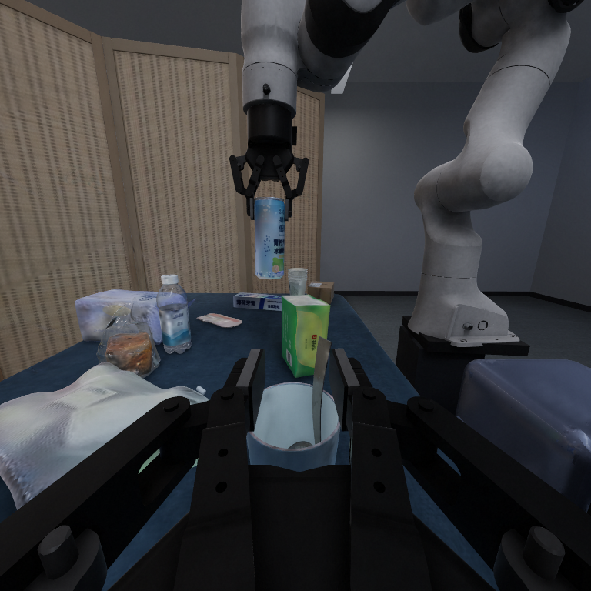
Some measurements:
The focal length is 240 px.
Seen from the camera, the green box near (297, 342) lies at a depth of 0.413 metres.
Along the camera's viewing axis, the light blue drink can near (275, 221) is 0.429 metres out.
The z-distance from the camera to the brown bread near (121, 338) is 0.424 metres.
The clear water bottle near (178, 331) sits 0.500 metres from the camera.
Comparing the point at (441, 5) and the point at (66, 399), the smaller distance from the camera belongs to the point at (66, 399).
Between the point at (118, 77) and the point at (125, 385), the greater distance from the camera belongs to the point at (118, 77).
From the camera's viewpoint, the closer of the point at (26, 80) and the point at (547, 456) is the point at (547, 456).
